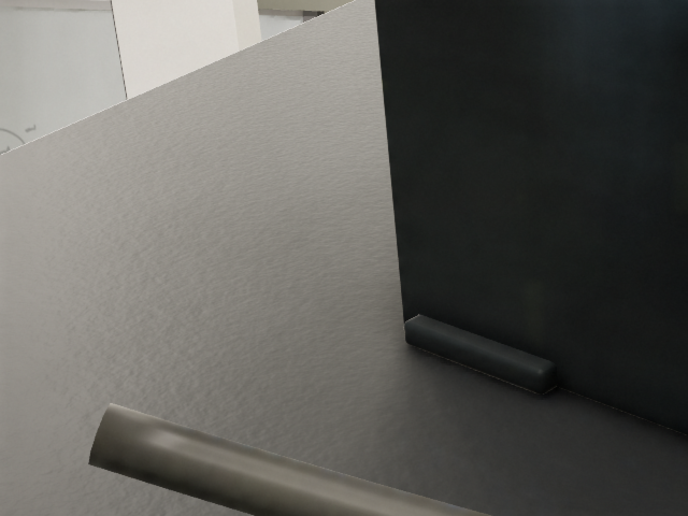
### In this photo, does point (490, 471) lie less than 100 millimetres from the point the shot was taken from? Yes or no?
No.

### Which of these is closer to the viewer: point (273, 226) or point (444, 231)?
Point (444, 231).

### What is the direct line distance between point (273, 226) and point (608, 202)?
~143 millimetres.

